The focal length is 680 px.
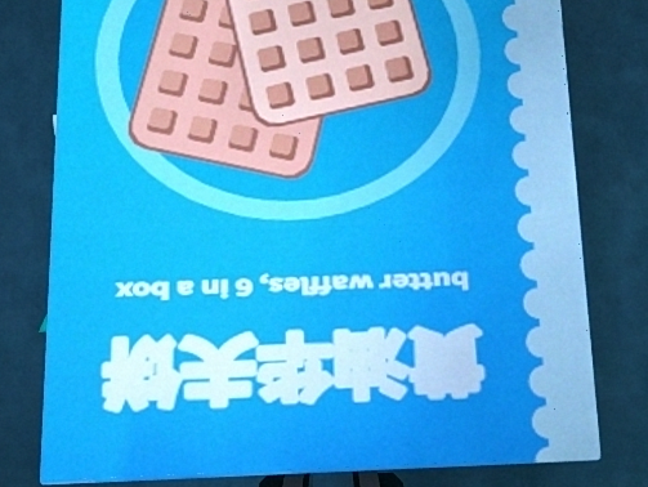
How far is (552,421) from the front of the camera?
0.164m

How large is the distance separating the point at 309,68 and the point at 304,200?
1.44 inches

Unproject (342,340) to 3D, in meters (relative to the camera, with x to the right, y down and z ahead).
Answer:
(0.004, 0.024, 0.169)

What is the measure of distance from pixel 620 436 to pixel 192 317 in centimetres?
19.8

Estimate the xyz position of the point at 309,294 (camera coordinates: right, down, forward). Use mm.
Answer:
(-4, 13, 171)

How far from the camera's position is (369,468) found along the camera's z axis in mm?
163

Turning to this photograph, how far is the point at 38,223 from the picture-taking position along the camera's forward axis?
0.967 ft

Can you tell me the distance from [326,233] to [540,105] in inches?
2.63

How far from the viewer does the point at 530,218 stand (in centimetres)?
17.4

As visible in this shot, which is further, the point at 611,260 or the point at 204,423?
the point at 611,260

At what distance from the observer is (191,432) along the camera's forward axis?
16.5cm

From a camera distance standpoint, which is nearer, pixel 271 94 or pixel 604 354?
pixel 271 94

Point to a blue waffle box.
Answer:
[356,238]

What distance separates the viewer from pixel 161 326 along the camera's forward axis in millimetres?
170

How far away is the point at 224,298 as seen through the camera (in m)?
0.171

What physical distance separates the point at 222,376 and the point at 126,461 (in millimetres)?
30

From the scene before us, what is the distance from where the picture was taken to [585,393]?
16.5cm
